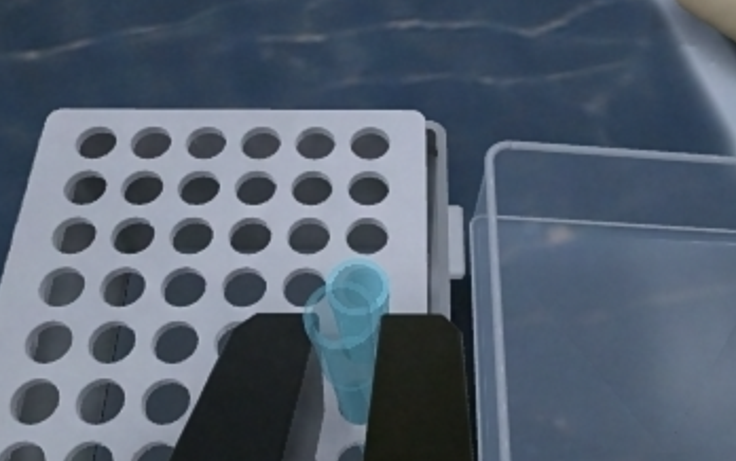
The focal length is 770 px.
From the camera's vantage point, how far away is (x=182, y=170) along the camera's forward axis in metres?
0.15

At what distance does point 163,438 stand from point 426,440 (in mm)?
62

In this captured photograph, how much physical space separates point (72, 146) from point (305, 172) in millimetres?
45

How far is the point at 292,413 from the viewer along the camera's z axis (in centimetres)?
8.1

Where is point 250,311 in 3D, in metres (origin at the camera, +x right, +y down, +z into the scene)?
(-0.020, 0.014, 0.134)

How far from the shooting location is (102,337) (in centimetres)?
19.0

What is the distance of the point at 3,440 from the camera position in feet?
0.41

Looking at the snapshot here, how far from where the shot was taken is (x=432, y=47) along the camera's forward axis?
24.4cm

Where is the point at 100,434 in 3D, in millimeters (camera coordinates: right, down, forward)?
(-42, 33, 124)

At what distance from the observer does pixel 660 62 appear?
0.777 feet

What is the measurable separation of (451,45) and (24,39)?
0.13 metres

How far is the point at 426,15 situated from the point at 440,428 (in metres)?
0.20

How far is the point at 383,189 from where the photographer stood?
7.17 inches

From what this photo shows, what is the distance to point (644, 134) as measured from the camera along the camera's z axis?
22.3 centimetres

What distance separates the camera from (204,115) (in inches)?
6.20

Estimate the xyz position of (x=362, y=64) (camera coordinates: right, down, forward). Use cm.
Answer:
(-0.1, -5.0, 24.1)
